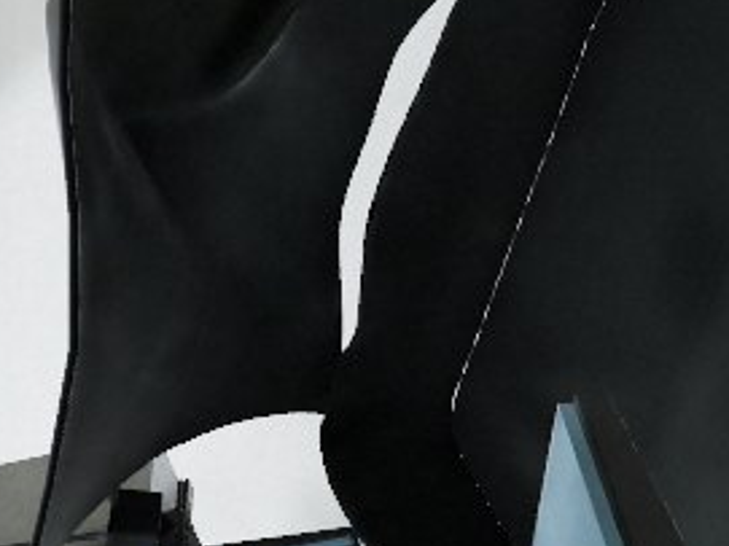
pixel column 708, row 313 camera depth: 39 cm
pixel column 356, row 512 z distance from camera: 44 cm
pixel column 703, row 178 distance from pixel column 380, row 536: 17 cm
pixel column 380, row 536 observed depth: 44 cm
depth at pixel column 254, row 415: 46 cm
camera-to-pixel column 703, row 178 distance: 39 cm
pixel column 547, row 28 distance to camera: 42 cm
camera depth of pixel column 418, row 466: 49 cm
